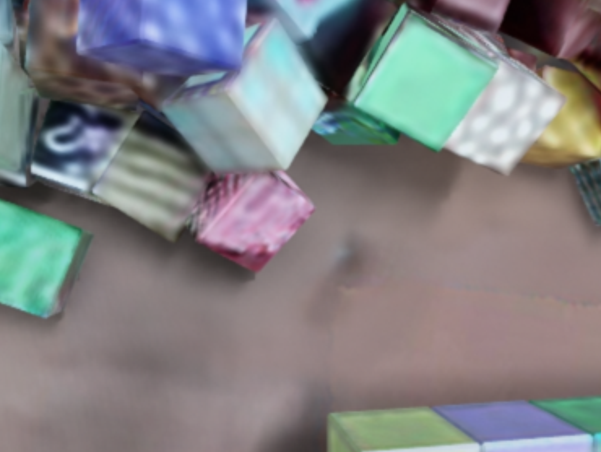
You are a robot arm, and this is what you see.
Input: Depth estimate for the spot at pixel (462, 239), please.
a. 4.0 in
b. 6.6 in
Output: b
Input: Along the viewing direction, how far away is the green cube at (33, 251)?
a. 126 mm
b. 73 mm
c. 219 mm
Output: a
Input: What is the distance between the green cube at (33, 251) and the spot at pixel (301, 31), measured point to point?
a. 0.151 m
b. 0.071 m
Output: b
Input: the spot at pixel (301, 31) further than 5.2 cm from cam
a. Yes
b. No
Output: a
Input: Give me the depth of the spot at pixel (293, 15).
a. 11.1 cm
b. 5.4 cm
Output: a
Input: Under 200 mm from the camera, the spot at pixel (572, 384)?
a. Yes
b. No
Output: a
